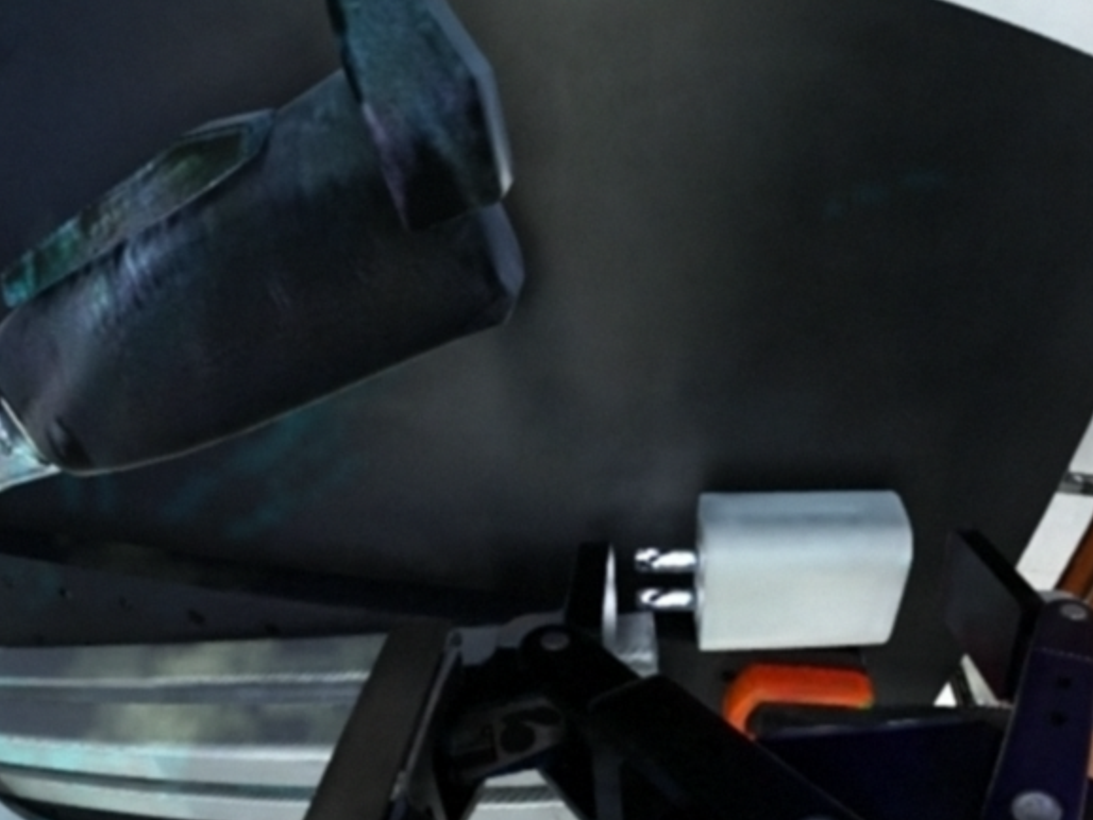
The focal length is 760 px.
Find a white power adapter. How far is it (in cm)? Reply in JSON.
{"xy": [769, 582], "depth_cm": 16.6}
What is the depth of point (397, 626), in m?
0.115
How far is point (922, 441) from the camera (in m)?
0.171
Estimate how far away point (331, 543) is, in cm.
19.0
